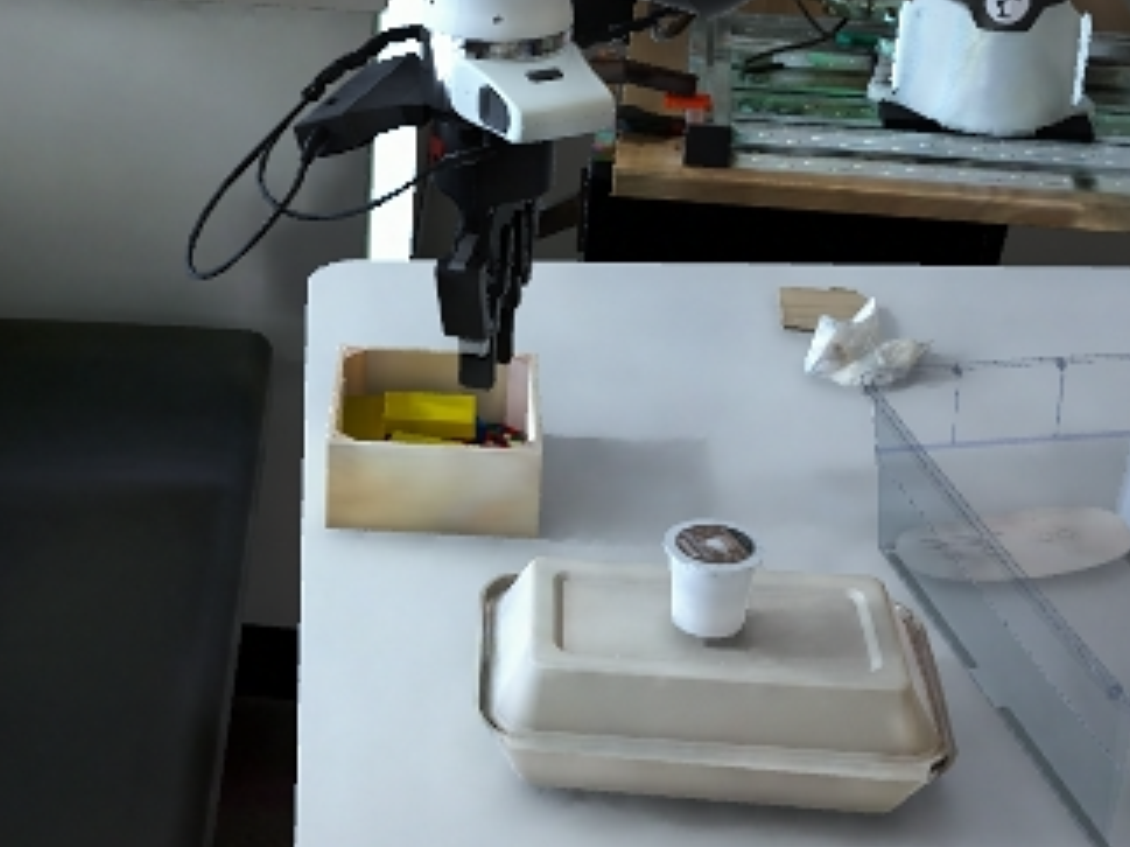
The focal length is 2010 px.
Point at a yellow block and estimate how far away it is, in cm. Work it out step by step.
Position in the image: (449, 414)
Edges: (385, 414), (475, 414)
Span in the image = 475 - 385 = 90 px
Actual span ≈ 5.9 cm
Distance from the camera = focal length * actual span / span in the image = 2010 * 5.9 / 90 = 131.8 cm
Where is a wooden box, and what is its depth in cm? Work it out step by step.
Position in the image: (460, 481)
Edges: (325, 435), (541, 446)
Span in the image = sqrt((541 - 325)^2 + (446 - 435)^2) = 216 px
Actual span ≈ 13.3 cm
Distance from the camera = focal length * actual span / span in the image = 2010 * 13.3 / 216 = 123.8 cm
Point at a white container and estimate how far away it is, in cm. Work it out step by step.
Position in the image: (715, 565)
Edges: (715, 521), (715, 637)
Span in the image = 637 - 521 = 116 px
Actual span ≈ 5.9 cm
Distance from the camera = focal length * actual span / span in the image = 2010 * 5.9 / 116 = 102.2 cm
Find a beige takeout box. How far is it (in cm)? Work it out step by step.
Position in the image: (781, 729)
Edges: (472, 671), (944, 698)
Span in the image = sqrt((944 - 472)^2 + (698 - 671)^2) = 473 px
Actual span ≈ 24.1 cm
Distance from the camera = focal length * actual span / span in the image = 2010 * 24.1 / 473 = 102.4 cm
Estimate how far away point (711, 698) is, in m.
1.00
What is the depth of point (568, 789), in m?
1.04
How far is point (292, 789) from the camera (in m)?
2.14
